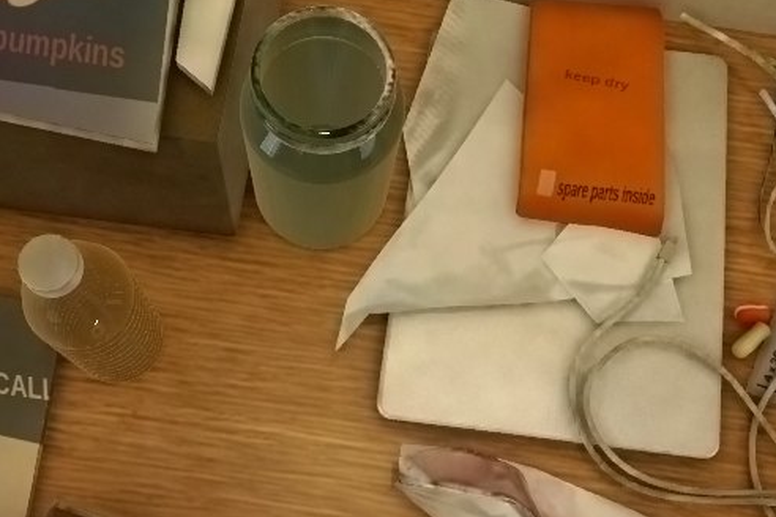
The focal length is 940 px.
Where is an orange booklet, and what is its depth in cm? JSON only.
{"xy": [573, 156], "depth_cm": 62.1}
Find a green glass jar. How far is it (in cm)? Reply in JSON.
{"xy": [303, 144], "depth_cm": 47.9}
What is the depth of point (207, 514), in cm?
58.5
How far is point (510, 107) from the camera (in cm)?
64.5
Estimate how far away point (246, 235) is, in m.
0.635
